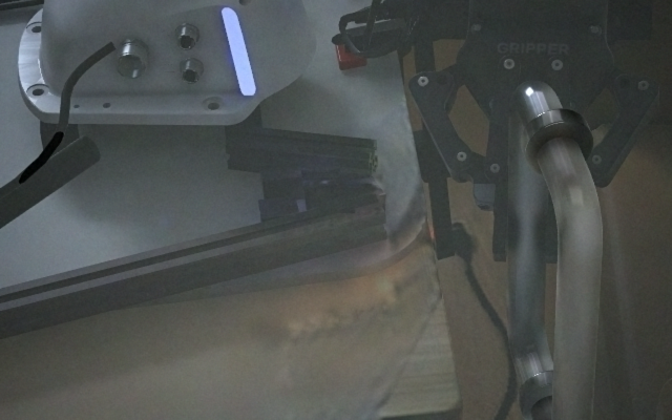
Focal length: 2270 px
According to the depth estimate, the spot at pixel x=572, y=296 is 42.6 inches from the camera.
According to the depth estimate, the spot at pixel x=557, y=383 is 44.7 inches from the camera.
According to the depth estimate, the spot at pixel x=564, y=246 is 41.8 inches from the camera.
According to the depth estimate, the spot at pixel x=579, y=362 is 43.9 inches from the camera.
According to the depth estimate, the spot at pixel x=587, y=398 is 44.8 inches from the camera.
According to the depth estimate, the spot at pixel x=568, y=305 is 42.8 inches from the camera.
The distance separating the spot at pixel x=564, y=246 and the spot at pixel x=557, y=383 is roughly 4.0 inches.
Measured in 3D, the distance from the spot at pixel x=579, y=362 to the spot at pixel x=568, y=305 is 1.7 inches.
